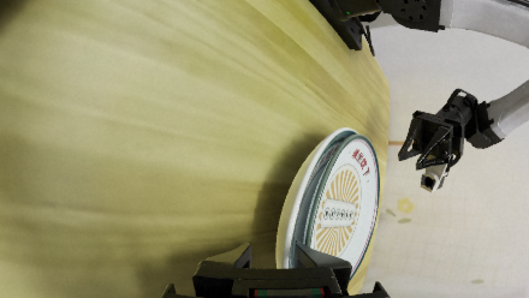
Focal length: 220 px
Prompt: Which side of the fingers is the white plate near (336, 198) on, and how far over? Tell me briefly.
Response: From here, 6.9 cm to the right.

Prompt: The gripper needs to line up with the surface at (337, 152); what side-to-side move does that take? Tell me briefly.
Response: Maybe 5.4 cm to the right.

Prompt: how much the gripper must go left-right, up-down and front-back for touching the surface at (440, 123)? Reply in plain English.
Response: About 26.0 cm to the right, 11.4 cm up and 10.3 cm forward.

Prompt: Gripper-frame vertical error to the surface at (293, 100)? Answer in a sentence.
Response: The up/down move of the end effector in its own frame that lines it up with the surface at (293, 100) is 12.6 cm up.

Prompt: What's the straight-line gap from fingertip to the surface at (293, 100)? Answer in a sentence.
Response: It measures 13.9 cm.

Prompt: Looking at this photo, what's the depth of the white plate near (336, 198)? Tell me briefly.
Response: Close to 22.5 cm.

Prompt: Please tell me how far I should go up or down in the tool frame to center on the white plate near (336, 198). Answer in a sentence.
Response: That's 2.5 cm up, gripper frame.

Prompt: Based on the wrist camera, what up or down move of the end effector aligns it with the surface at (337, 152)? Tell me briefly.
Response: Roughly 8.0 cm up.

